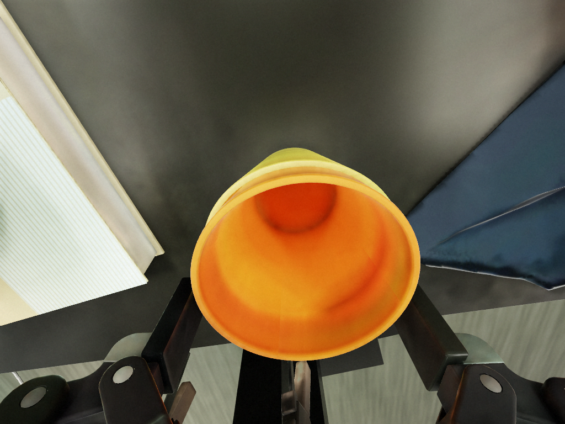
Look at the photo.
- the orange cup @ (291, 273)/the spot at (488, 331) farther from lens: The spot at (488, 331)
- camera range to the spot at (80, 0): 5.4 inches
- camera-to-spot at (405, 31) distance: 5.6 inches
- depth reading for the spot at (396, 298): 3.8 inches
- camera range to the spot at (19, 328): 9.5 inches
